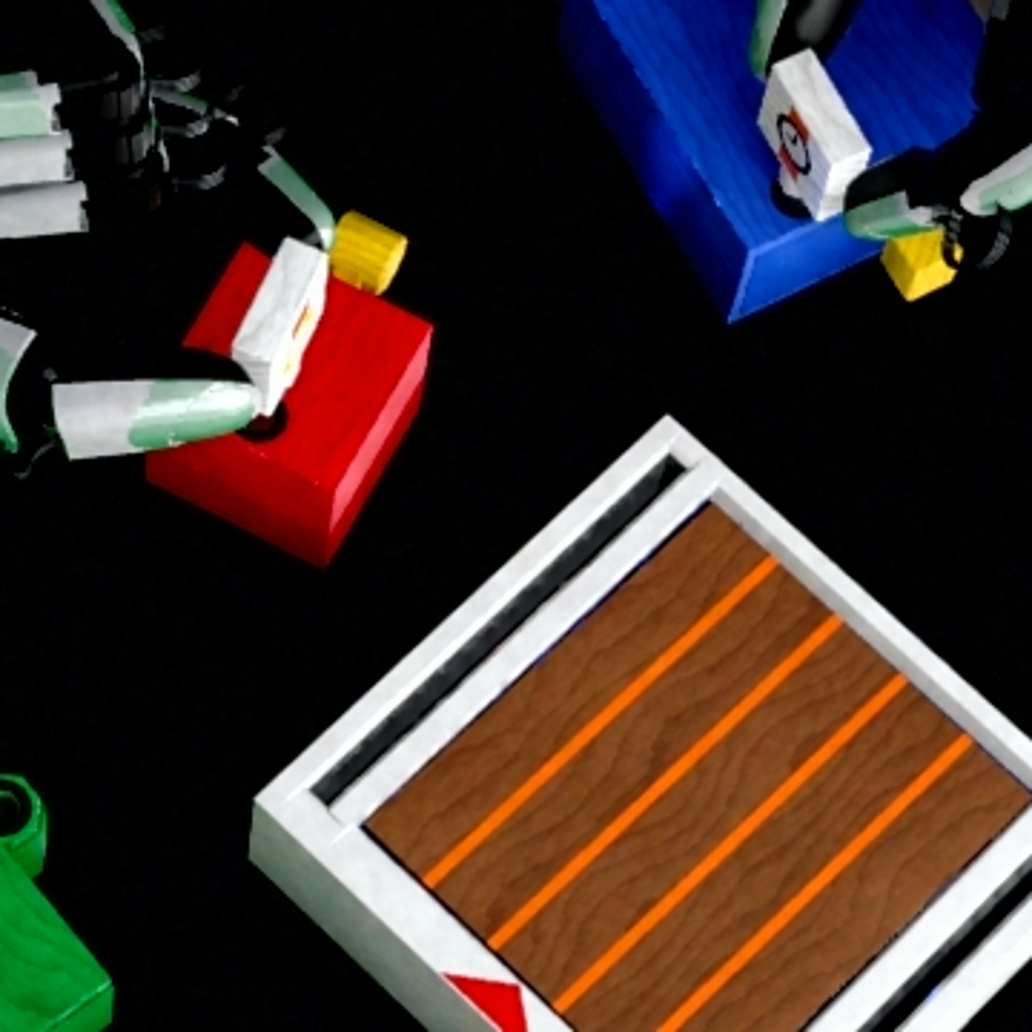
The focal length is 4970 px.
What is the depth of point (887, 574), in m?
1.368
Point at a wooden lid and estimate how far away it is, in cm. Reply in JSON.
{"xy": [738, 801], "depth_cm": 128.9}
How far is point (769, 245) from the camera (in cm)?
135.6
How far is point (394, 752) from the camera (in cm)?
128.8
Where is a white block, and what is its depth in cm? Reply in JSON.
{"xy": [812, 113], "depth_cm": 131.3}
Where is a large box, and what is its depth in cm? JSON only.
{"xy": [517, 617], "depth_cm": 133.2}
